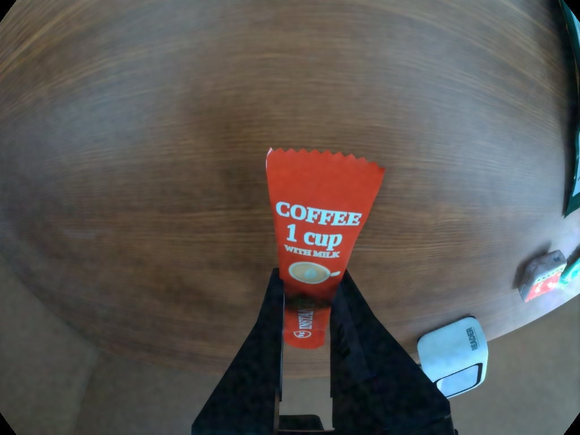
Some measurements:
What is the distance between the camera and the red package at (323, 191), in centimetres?
Answer:
6.8 cm.
What is the distance between the camera and the point at (260, 107), in centimetres?
Answer:
8.9 cm.
What is the distance between the camera and the barcode scanner at (440, 355), in centimetres?
Answer:
21.7 cm.
What is the distance between the camera and the point at (224, 412), in centimetres?
Answer:
4.5 cm.
What is the distance between the camera and the point at (30, 135), in centimetres?
Answer:
8.2 cm.
